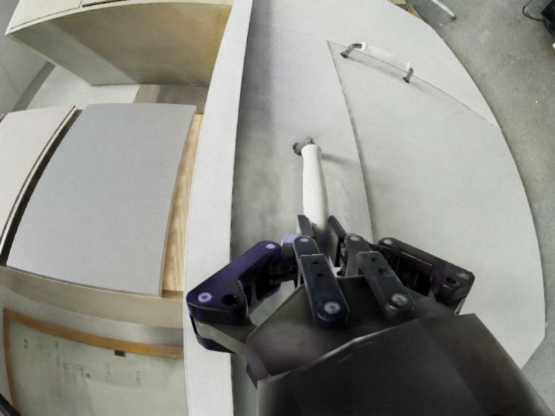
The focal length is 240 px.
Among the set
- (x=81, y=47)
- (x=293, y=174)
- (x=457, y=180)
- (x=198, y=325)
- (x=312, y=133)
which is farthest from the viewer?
(x=81, y=47)

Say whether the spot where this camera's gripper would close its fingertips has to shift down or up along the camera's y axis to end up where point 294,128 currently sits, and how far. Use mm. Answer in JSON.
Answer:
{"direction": "up", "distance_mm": 94}

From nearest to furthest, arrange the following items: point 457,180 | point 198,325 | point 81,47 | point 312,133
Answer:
point 198,325
point 312,133
point 457,180
point 81,47

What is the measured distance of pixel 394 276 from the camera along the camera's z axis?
8.7 centimetres

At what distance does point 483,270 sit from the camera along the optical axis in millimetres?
250

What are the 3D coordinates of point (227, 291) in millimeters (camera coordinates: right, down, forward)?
(-19, 32, 87)

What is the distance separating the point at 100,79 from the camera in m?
0.83

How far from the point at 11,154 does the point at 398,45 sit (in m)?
0.87

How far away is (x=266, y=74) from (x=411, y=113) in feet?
0.75

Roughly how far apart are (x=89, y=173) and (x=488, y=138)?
32.56 inches

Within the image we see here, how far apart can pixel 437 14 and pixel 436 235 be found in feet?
4.05

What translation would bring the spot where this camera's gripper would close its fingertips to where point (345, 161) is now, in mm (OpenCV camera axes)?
(40, -62, 57)

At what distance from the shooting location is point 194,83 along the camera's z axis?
1.01 meters

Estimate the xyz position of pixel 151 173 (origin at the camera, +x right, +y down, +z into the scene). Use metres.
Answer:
(-0.193, -0.053, 0.332)

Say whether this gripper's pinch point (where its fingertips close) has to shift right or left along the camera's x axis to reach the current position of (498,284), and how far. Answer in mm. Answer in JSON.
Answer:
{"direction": "right", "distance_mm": 324}

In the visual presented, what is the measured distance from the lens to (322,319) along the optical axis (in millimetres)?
69

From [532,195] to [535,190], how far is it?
0.063 feet

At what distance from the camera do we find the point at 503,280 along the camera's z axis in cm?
26.1

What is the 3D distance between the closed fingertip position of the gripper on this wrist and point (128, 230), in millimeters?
245

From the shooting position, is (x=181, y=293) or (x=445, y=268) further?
(x=181, y=293)

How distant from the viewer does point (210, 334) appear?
81mm

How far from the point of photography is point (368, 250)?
11.6cm

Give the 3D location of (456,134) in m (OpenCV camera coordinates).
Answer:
(0.328, -0.135, 0.343)

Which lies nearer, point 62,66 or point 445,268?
point 445,268

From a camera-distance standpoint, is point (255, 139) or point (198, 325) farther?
point (255, 139)

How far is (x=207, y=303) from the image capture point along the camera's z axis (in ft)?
0.26

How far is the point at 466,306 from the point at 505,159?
47.5 cm
